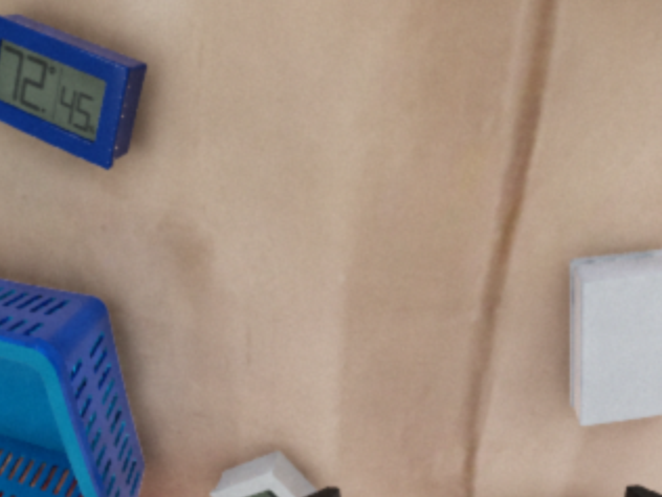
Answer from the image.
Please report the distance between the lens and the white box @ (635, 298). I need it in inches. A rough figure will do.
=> 7 in
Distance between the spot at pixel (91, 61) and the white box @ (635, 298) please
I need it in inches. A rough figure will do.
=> 7 in
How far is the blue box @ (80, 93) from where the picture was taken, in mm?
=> 177 mm
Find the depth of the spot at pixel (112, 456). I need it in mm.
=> 214 mm
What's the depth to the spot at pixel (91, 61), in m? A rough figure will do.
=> 0.17 m
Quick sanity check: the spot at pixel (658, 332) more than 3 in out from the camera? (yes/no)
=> yes
